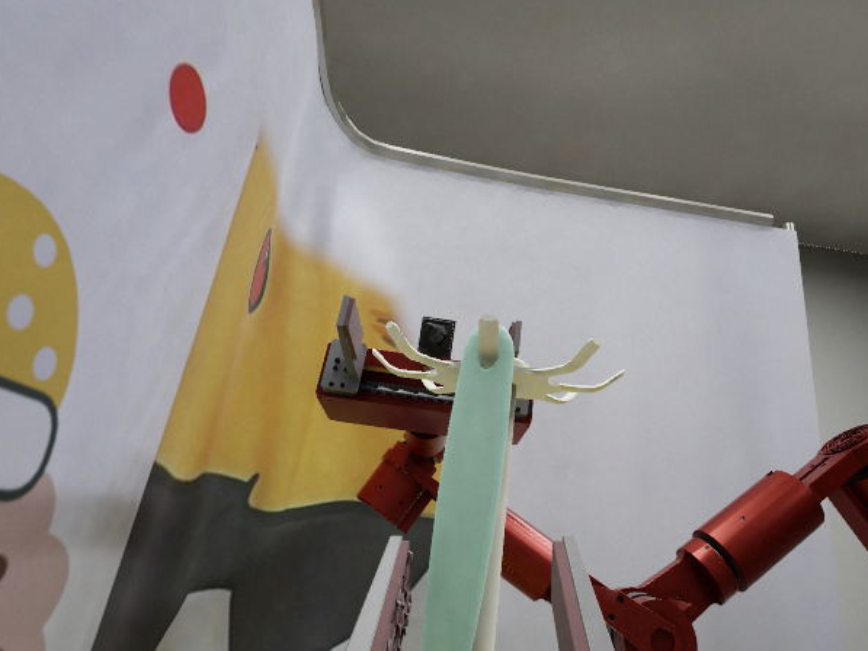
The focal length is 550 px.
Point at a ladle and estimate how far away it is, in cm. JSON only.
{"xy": [451, 597], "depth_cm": 16.6}
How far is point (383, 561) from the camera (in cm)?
14.2
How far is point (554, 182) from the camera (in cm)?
85.7
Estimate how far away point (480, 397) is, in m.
0.183
